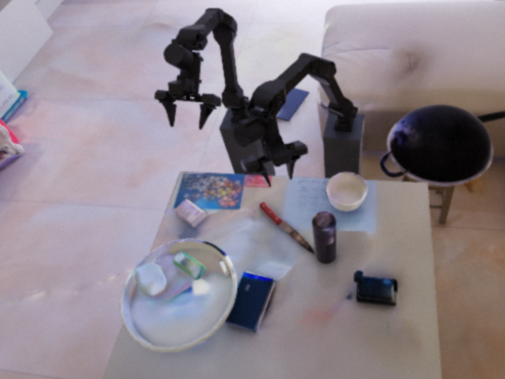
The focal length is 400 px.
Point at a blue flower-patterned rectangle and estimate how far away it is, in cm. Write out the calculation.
Position in the image: (202, 186)
Opposite edges: (178, 190), (242, 191)
Size in pixels = √((242 - 178)² + (191 - 190)²) = 64 px
Real size ≈ 22.5 cm
Depth = focal length × real size / size in pixels = 400 × 22.5 / 64 = 140.6 cm
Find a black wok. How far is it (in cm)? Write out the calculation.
Position in the image: (459, 156)
Opposite edges: (390, 138), (491, 147)
Size in pixels = √((491 - 390)² + (147 - 138)²) = 101 px
Real size ≈ 34.3 cm
Depth = focal length × real size / size in pixels = 400 × 34.3 / 101 = 135.8 cm
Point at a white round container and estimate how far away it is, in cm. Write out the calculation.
Position in the image: (349, 190)
Opposite edges: (328, 197), (366, 184)
Size in pixels = √((366 - 328)² + (197 - 184)²) = 40 px
Real size ≈ 12.8 cm
Depth = focal length × real size / size in pixels = 400 × 12.8 / 40 = 128.0 cm
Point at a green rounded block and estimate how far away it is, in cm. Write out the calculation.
Position in the image: (189, 265)
Opposite edges: (175, 256), (203, 275)
Size in pixels = √((203 - 175)² + (275 - 256)²) = 34 px
Real size ≈ 9.5 cm
Depth = focal length × real size / size in pixels = 400 × 9.5 / 34 = 111.8 cm
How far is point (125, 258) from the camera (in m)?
1.79
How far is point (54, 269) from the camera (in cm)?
180.0
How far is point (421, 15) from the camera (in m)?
1.89
